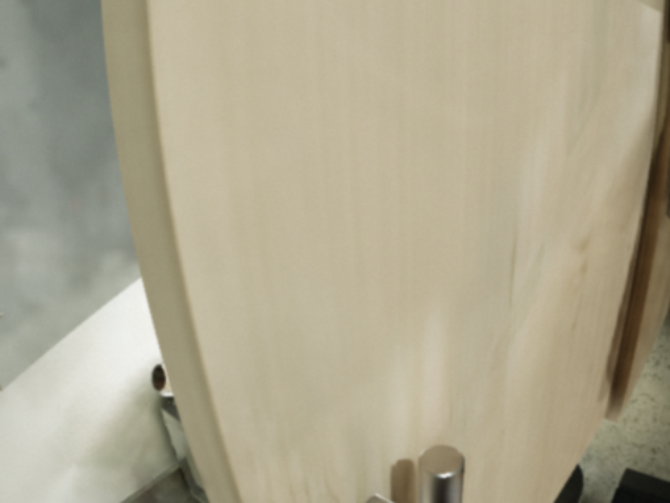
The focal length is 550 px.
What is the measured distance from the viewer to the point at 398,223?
0.140 metres

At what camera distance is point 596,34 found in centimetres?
22.7

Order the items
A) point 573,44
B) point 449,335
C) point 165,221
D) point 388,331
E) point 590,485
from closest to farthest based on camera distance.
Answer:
point 165,221
point 388,331
point 449,335
point 573,44
point 590,485

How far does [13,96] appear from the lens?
627 millimetres

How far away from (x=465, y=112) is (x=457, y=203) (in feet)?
0.090

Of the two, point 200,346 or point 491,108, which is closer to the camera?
point 200,346

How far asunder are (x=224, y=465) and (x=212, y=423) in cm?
1.3

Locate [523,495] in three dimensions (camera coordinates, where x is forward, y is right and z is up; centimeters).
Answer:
(30.6, 11.7, -15.4)

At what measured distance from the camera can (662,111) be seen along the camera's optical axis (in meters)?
0.364

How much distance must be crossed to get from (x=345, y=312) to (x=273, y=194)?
1.53 inches

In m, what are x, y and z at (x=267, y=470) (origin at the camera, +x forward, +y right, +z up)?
(0.121, -0.017, -0.051)

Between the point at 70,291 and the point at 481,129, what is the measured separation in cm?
74.3

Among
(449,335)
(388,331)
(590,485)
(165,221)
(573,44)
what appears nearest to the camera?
(165,221)

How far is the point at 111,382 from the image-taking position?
3.280ft

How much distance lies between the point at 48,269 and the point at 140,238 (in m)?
0.713

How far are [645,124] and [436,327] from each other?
11.15 inches

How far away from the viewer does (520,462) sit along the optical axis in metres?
0.280

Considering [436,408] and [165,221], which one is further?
[436,408]

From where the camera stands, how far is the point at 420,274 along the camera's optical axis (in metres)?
0.154

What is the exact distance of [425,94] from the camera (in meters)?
0.137

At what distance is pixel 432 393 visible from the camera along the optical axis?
17.6cm

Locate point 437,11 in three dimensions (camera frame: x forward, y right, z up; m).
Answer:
(0.132, 0.025, 0.063)
